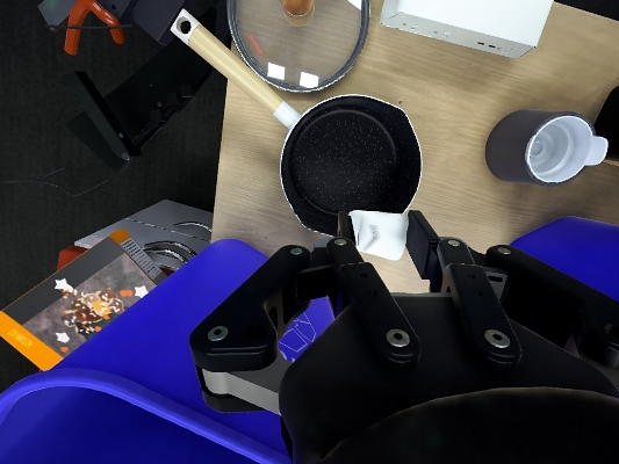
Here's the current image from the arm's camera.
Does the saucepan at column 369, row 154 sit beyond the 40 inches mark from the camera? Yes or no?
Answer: no
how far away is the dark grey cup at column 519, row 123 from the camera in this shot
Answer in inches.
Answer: It's 14.3 inches away.
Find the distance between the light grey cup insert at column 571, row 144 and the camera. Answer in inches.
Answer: Somewhere near 14.2 inches.
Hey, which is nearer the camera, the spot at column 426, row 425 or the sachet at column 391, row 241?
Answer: That would be the spot at column 426, row 425.
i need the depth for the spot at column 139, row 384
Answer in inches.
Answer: Roughly 7.0 inches.
